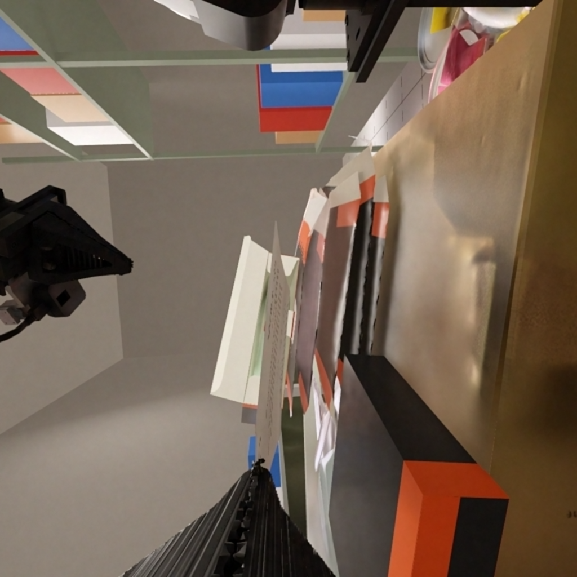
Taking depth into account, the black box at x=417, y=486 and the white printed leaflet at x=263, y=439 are 3.1 in apart.
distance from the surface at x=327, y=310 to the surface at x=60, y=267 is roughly 11.1 in
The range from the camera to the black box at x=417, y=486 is 6.1 in.
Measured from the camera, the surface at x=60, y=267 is 12.4 in away.
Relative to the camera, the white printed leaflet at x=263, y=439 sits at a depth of 5.4 in.
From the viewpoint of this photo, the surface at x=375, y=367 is 11.7 in away.
